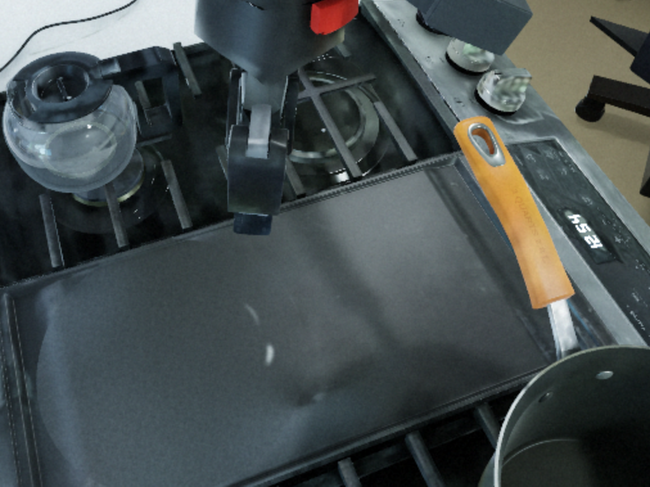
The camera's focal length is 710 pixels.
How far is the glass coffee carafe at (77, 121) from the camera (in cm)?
66.3
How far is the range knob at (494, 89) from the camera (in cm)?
79.9
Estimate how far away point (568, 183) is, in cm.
72.8
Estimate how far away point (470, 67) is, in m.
0.81
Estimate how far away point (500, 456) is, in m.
0.41
